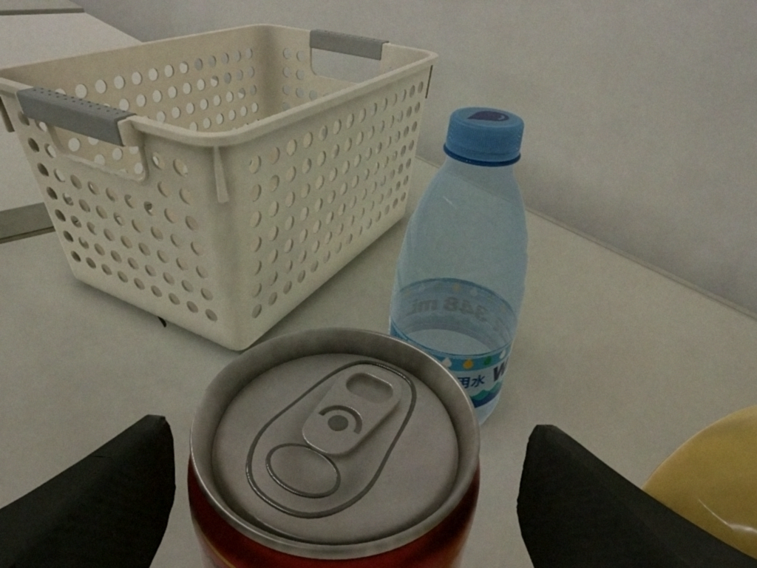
<question>Which side would I find the clear water bottle @ 465,255 on relative to my fingers, left or right?</question>
<answer>right</answer>
<question>Quick one: in the hand's frame, is the clear water bottle @ 465,255 up or down from the tool line, and how far? [millimetres]</question>
<answer>12 up</answer>
<question>how far forward must the claw go to be level with the clear water bottle @ 465,255
[millimetres] Just the number.</question>
<answer>124</answer>
<question>What's the distance from the claw tips to the white basket @ 248,254? [millimetres] Just the number.</question>
<answer>201</answer>
<question>What is the remaining forward travel for the fingers to reach point 643,251? [millimetres] Just the number.</question>
<answer>338</answer>
<question>Relative to my gripper, is point 115,316 on the left or the right?</question>
<answer>left</answer>
